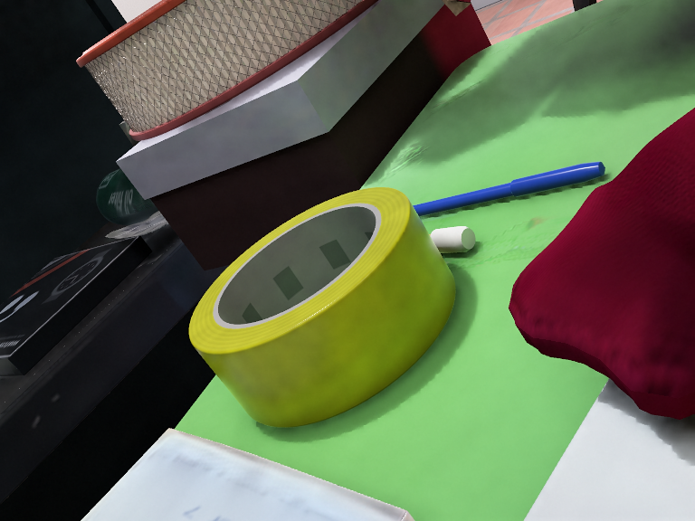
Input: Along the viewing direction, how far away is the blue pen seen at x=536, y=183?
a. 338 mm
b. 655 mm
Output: a. 338 mm
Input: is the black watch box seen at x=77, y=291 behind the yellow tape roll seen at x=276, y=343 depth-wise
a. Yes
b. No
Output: a. Yes
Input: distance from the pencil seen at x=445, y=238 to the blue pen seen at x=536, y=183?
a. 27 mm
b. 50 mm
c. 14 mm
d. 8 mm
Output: b. 50 mm
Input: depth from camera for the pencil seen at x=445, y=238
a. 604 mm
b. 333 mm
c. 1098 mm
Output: b. 333 mm
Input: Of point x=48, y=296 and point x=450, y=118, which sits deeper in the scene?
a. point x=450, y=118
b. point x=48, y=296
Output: b. point x=48, y=296
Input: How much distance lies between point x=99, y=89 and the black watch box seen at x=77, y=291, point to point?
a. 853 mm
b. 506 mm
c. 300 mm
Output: b. 506 mm
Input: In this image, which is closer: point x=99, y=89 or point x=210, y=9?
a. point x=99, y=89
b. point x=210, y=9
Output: b. point x=210, y=9
